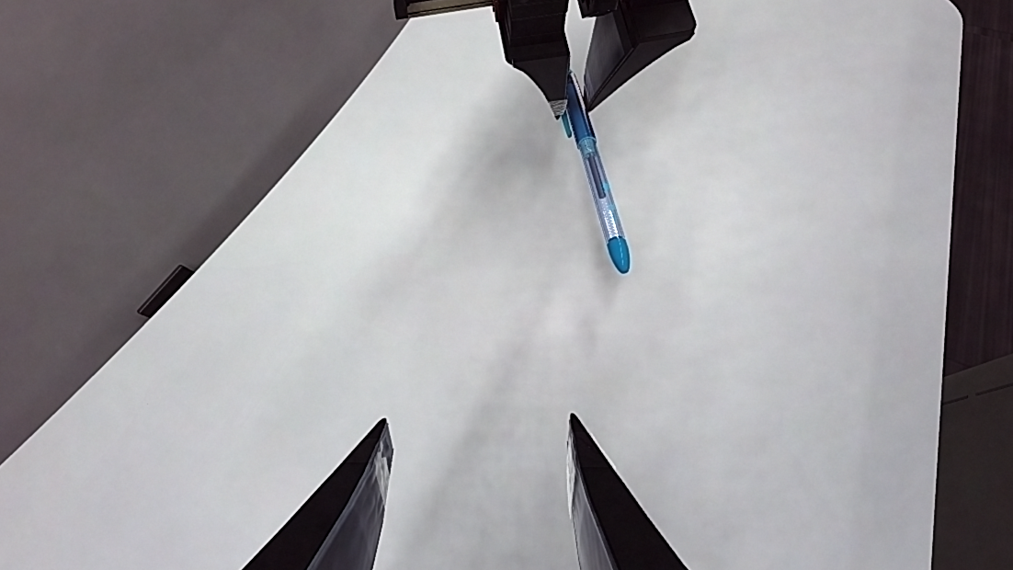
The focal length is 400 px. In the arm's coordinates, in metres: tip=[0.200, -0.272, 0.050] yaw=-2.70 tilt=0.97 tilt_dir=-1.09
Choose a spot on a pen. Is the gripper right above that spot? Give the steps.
Pen: at (600, 185)
Spot straight below the gripper: (509, 451)
Offset right in the picture ≈ 0.058 m
Offset up in the picture ≈ 0.132 m
Picture right, in the arm's axes = (cos(yaw), sin(yaw)) = (cos(-2.70), sin(-2.70)) = (-0.904, -0.427)
Picture up, in the arm's axes = (-sin(yaw), cos(yaw)) = (0.427, -0.904)
Move = offset right · picture right + offset up · picture up = 0.058 · (-0.904, -0.427) + 0.132 · (0.427, -0.904) = (0.004, -0.144) m
Goal = tip + move = (0.200, -0.272) + (0.004, -0.144) = (0.204, -0.416) m
Distance to move = √(0.004² + (-0.144)²) = 0.144 m
Lined up (within 0.02 m)? 0.144 ≥ 0.02, so no
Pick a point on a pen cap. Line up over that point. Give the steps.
Pen cap: at (574, 110)
Spot straight below the gripper: (509, 451)
Offset right in the picture ≈ 0.049 m
Offset up in the picture ≈ 0.189 m
Picture right, in the arm's axes = (cos(yaw), sin(yaw)) = (cos(-2.70), sin(-2.70)) = (-0.904, -0.427)
Picture up, in the arm's axes = (-sin(yaw), cos(yaw)) = (0.427, -0.904)
Move = offset right · picture right + offset up · picture up = 0.049 · (-0.904, -0.427) + 0.189 · (0.427, -0.904) = (0.036, -0.192) m
Goal = tip + move = (0.200, -0.272) + (0.036, -0.192) = (0.236, -0.464) m
Distance to move = √(0.036² + (-0.192)²) = 0.195 m
Lined up already (within 0.02 m)? 0.195 ≥ 0.02, so no
